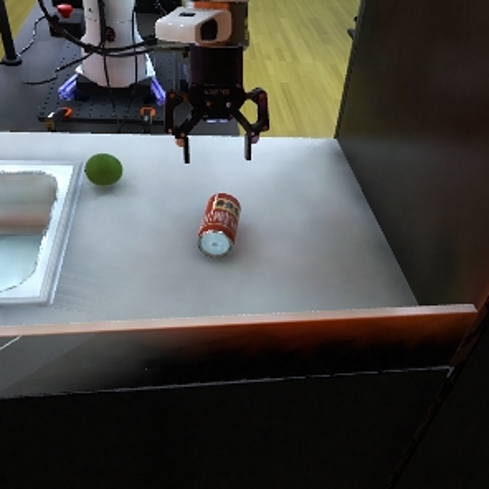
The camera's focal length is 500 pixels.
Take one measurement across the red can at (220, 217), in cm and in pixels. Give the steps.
True span ≈ 10.9 cm
Endpoints: (212, 257), (225, 193)
Apparent span = √((225 - 212)² + (257 - 193)²) = 65 px
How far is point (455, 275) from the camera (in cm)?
64.1
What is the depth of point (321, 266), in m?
0.784
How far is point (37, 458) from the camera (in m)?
0.648
